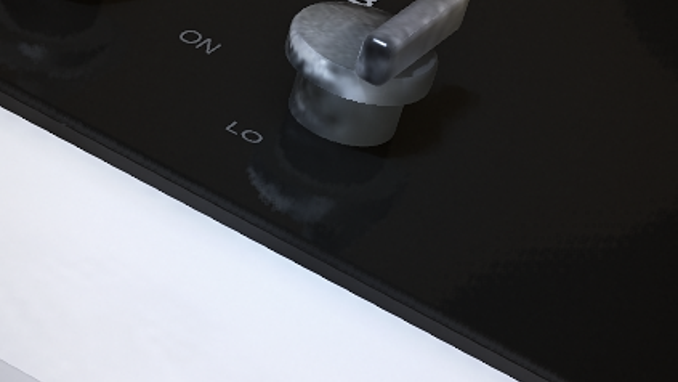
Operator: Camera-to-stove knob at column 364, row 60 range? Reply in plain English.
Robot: The camera's distance to the stove knob at column 364, row 60 comes out to 754 millimetres.
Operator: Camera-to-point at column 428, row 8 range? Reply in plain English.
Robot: The camera's distance to the point at column 428, row 8 comes out to 771 millimetres.
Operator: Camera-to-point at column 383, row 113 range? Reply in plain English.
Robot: The camera's distance to the point at column 383, row 113 comes out to 772 millimetres.
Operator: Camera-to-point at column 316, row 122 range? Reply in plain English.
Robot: The camera's distance to the point at column 316, row 122 comes out to 773 millimetres.
